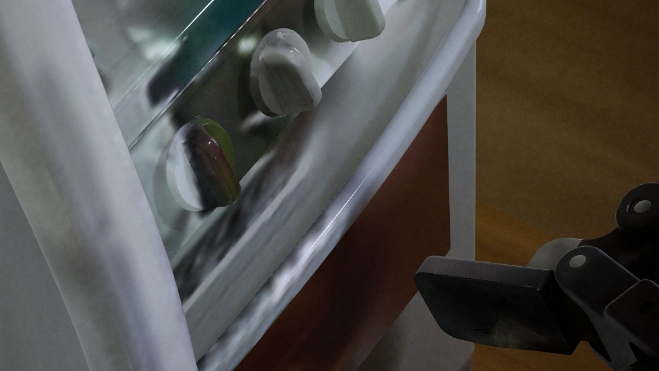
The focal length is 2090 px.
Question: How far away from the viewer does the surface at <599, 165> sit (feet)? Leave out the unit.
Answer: 7.5

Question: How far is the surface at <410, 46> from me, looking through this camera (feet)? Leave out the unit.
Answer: 4.7

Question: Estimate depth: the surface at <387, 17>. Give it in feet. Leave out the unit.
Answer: 4.5

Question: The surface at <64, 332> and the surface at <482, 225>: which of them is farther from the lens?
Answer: surface at <482, 225>

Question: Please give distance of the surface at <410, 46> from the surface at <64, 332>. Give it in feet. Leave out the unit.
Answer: 2.9

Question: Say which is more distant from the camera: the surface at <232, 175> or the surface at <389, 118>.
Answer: surface at <389, 118>

